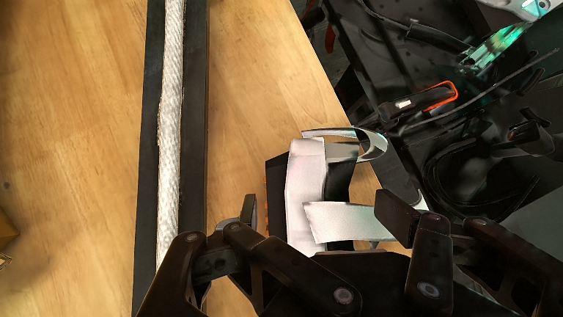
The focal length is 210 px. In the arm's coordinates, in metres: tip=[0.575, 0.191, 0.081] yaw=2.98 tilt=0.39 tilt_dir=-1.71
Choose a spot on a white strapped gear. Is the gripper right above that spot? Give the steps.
White strapped gear: at (312, 227)
Spot straight below the gripper: (304, 193)
Offset right in the image ≈ 0.003 m
Offset up in the image ≈ -0.029 m
Image right, in the arm's axes = (cos(yaw), sin(yaw)) = (cos(2.98), sin(2.98)) = (-0.987, 0.161)
Image up, in the arm's axes = (-sin(yaw), cos(yaw)) = (-0.161, -0.987)
Move = offset right × image right + offset up × image up = 0.003 × (-0.987, 0.161) + (-0.029) × (-0.161, -0.987) = (0.002, 0.029) m
Goal = tip + move = (0.575, 0.191) + (0.002, 0.029) = (0.577, 0.220) m
Length of the move = √(0.002² + 0.029²) = 0.029 m
Lined up (within 0.02 m)? 0.029 ≥ 0.02, so no
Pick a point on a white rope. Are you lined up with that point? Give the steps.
White rope: at (167, 229)
Spot straight below the gripper: (304, 193)
Offset right in the image ≈ -0.133 m
Offset up in the image ≈ -0.029 m
Image right, in the arm's axes = (cos(yaw), sin(yaw)) = (cos(2.98), sin(2.98)) = (-0.987, 0.161)
Image up, in the arm's axes = (-sin(yaw), cos(yaw)) = (-0.161, -0.987)
Move = offset right × image right + offset up × image up = -0.133 × (-0.987, 0.161) + (-0.029) × (-0.161, -0.987) = (0.136, 0.007) m
Goal = tip + move = (0.575, 0.191) + (0.136, 0.007) = (0.711, 0.198) m
Length of the move = √(0.136² + 0.007²) = 0.136 m
Lined up (within 0.02 m)? 0.136 ≥ 0.02, so no
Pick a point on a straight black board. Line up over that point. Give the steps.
Straight black board: at (190, 201)
Spot straight below the gripper: (304, 193)
Offset right in the image ≈ -0.117 m
Offset up in the image ≈ -0.004 m
Image right, in the arm's axes = (cos(yaw), sin(yaw)) = (cos(2.98), sin(2.98)) = (-0.987, 0.161)
Image up, in the arm's axes = (-sin(yaw), cos(yaw)) = (-0.161, -0.987)
Move = offset right × image right + offset up × image up = -0.117 × (-0.987, 0.161) + (-0.004) × (-0.161, -0.987) = (0.116, -0.015) m
Goal = tip + move = (0.575, 0.191) + (0.116, -0.015) = (0.691, 0.176) m
Length of the move = √(0.116² + (-0.015)²) = 0.117 m
Lined up before moving (within 0.02 m)? 0.117 ≥ 0.02, so no
